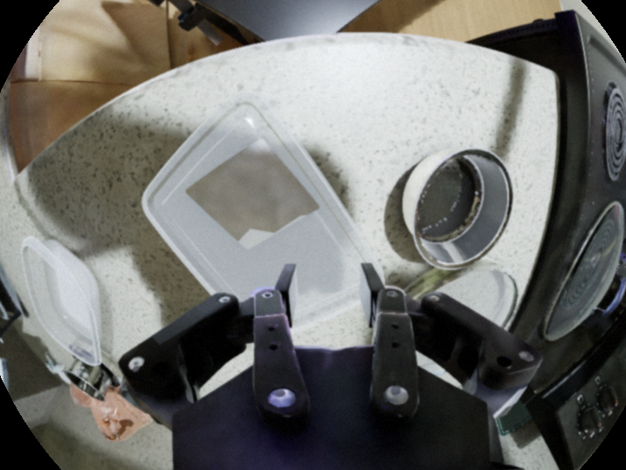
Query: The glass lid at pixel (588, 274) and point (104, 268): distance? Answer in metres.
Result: About 0.687 m
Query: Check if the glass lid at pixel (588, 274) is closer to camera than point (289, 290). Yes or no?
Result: No
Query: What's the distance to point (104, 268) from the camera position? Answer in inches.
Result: About 8.7 in
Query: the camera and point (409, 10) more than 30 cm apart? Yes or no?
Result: Yes
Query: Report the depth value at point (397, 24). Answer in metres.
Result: About 0.749 m
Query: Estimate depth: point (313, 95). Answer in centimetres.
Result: About 16.6 cm
